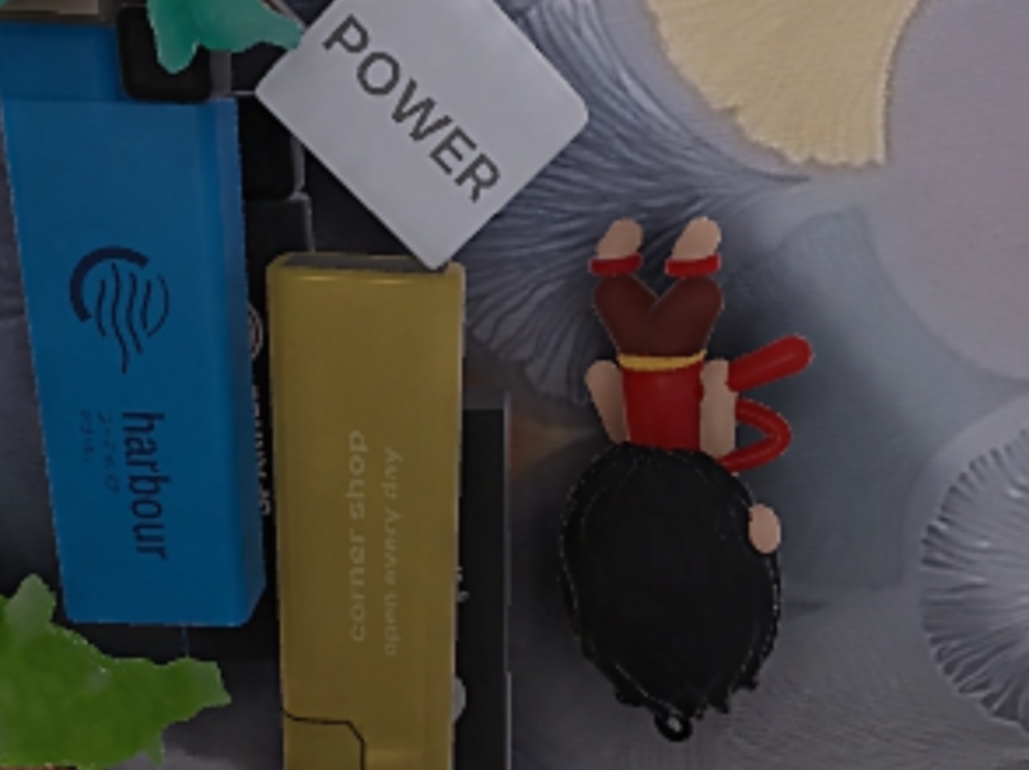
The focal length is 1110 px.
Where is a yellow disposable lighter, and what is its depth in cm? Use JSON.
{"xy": [348, 428], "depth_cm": 13.6}
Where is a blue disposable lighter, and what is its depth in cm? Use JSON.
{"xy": [106, 229], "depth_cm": 12.7}
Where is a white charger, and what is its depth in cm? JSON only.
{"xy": [390, 127], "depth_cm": 12.1}
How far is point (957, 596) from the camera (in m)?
0.174
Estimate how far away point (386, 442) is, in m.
0.137
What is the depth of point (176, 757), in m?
0.182
